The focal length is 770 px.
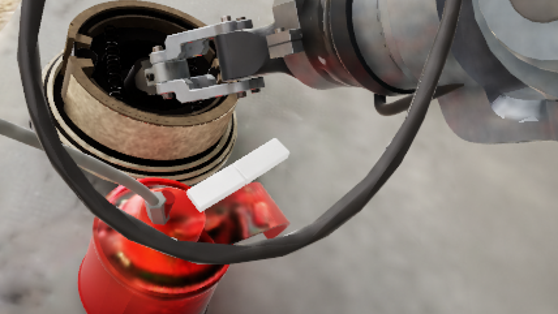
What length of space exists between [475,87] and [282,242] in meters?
0.12

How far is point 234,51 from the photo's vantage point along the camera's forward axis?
1.283 ft

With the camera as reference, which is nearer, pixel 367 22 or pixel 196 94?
pixel 367 22

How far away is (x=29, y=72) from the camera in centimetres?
22.3

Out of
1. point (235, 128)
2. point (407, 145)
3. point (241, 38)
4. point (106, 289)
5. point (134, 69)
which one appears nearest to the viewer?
point (407, 145)

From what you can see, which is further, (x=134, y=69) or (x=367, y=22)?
(x=134, y=69)

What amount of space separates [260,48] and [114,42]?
0.19 m

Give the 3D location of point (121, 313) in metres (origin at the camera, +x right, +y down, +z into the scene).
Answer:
(-0.091, 0.091, 0.449)

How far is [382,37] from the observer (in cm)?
32.2

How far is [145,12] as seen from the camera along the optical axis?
0.58 meters

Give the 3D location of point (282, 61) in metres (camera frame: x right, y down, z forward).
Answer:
(0.002, -0.048, 0.390)

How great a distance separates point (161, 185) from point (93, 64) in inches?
3.96

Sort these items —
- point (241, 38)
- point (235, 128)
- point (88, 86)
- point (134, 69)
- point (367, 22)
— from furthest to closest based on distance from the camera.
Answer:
point (235, 128), point (134, 69), point (88, 86), point (241, 38), point (367, 22)

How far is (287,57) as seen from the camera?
1.259 feet

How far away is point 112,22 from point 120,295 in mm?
219

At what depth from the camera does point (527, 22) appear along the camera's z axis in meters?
0.24

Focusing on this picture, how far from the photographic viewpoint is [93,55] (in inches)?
20.89

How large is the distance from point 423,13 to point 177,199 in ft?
0.69

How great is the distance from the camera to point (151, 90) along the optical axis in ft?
1.47

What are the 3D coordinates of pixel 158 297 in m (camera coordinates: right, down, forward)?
(-0.067, 0.079, 0.431)

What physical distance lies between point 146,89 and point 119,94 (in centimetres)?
5.7

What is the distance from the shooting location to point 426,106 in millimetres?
243
